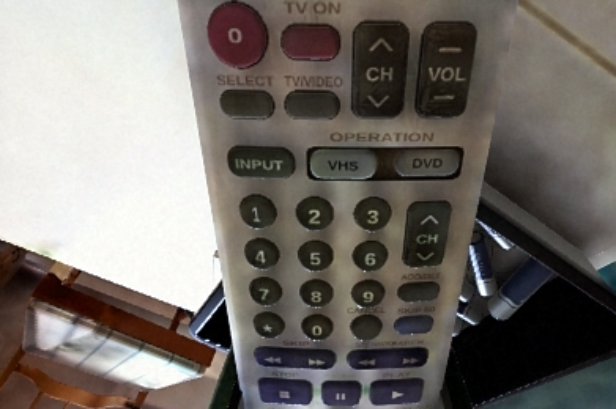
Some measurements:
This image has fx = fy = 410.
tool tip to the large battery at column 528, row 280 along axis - 0.083 m
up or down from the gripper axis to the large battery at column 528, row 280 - Down
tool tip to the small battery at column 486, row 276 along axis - 0.089 m
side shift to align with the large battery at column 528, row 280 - 0.095 m right
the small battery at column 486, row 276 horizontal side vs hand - Right
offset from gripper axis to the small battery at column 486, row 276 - 0.075 m right, 0.033 m down
